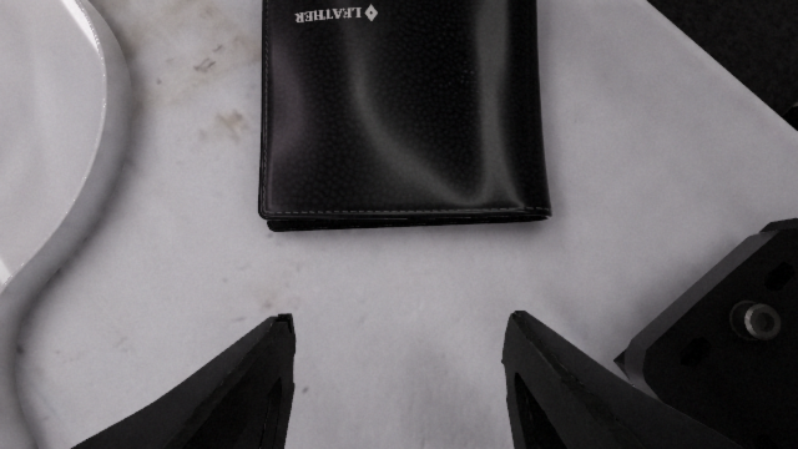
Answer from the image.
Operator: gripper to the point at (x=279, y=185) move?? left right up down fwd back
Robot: 4.5 centimeters to the left, 0.6 centimeters up, 7.1 centimeters forward.
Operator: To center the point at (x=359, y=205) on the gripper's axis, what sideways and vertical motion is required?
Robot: 1.4 centimeters to the left, 0.1 centimeters up.
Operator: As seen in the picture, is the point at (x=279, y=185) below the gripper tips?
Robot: No.
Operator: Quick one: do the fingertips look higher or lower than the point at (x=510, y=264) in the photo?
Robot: Lower.
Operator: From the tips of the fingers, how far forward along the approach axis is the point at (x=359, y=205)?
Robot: 6.6 centimeters.
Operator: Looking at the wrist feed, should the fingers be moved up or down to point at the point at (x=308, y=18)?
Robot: Up.
